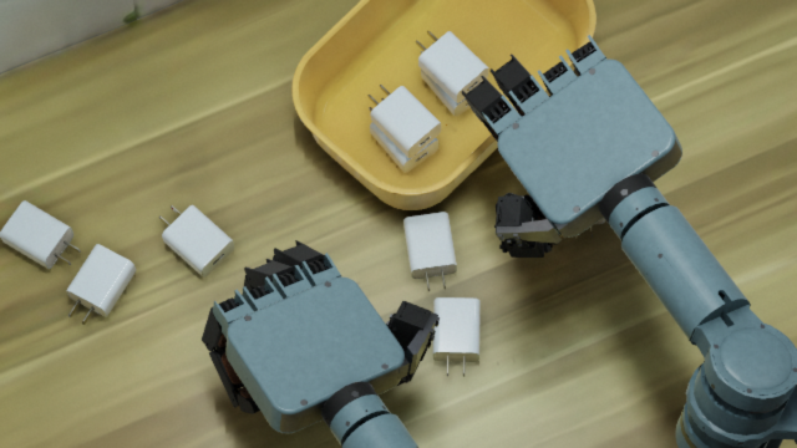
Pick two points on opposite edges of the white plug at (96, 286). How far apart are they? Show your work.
Physical size: about 3.7 cm
Opposite edges: (77, 274), (117, 299)
Size in the image = sqrt((117 - 77)^2 + (299 - 274)^2) = 47 px
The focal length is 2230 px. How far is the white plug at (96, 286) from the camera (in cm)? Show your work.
Distance from the camera = focal length * physical size / size in the image = 2230 * 3.7 / 47 = 175.6 cm
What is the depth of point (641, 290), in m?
1.779
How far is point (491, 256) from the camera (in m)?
1.794
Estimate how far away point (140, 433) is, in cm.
175.0
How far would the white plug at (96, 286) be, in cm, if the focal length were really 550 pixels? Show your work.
Distance from the camera = focal length * physical size / size in the image = 550 * 3.7 / 47 = 43.3 cm
